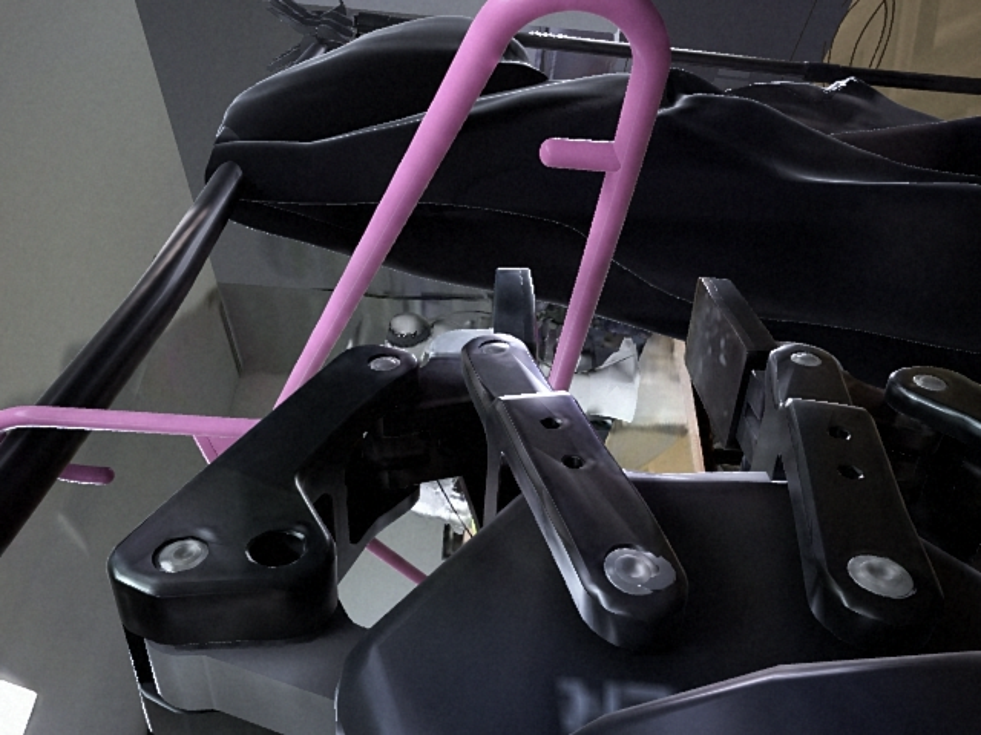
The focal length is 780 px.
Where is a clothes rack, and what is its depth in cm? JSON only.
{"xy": [97, 377], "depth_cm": 30.5}
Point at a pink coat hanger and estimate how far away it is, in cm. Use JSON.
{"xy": [456, 98], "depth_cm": 14.6}
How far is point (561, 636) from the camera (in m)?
0.080
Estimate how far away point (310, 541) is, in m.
0.088
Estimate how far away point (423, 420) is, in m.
0.126
